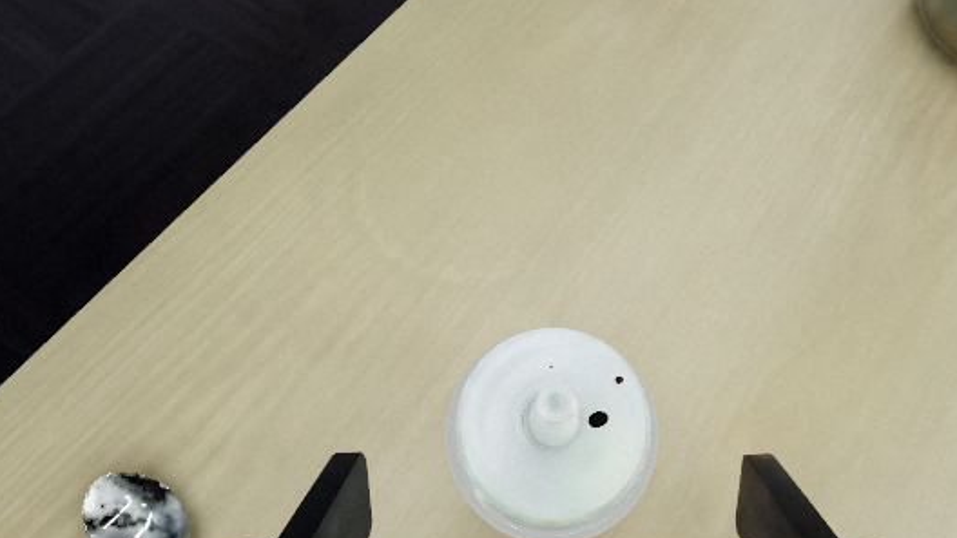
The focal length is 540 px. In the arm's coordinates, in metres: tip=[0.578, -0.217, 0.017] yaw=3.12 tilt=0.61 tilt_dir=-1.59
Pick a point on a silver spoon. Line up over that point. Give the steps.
Silver spoon: at (136, 508)
Spot straight below the gripper: (551, 461)
Error right in the image ≈ -0.184 m
Error up in the image ≈ -0.016 m
Image right, in the arm's axes = (cos(yaw), sin(yaw)) = (cos(3.12), sin(3.12)) = (-1.000, 0.022)
Image up, in the arm's axes = (-sin(yaw), cos(yaw)) = (-0.022, -1.000)
Move = error right × image right + error up × image up = -0.184 × (-1.000, 0.022) + (-0.016) × (-0.022, -1.000) = (0.184, 0.012) m
Target = tip + move = (0.578, -0.217) + (0.184, 0.012) = (0.762, -0.205) m
Length of the move = √(0.184² + 0.012²) = 0.184 m
Lined up already (within 0.02 m)? 0.184 ≥ 0.02, so no
